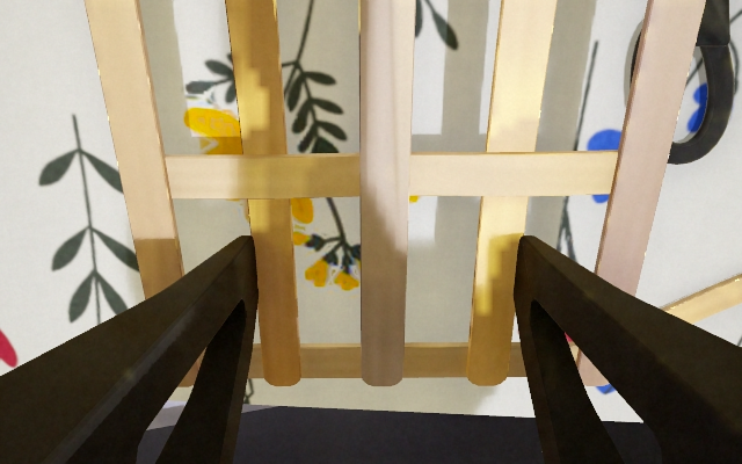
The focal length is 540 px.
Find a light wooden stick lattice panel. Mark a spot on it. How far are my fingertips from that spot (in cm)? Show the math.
Where the fingertips would meet: at (386, 258), depth ≈ 12.3 cm
Light wooden stick lattice panel: at (626, 173), depth ≈ 11.1 cm
Ahead = object depth − fingertip depth = 11.1 − 12.3 = -1.2 cm
Right of the fingertips ≈ 4.9 cm
Down from the fingertips ≈ -1.8 cm
Straight-line distance = √(ahead² + right² + down²) = √((-1.2)² + 4.9² + (-1.8)²) = 5.4 cm
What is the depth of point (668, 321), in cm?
7.6
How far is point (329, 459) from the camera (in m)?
0.330
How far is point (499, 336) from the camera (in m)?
0.129
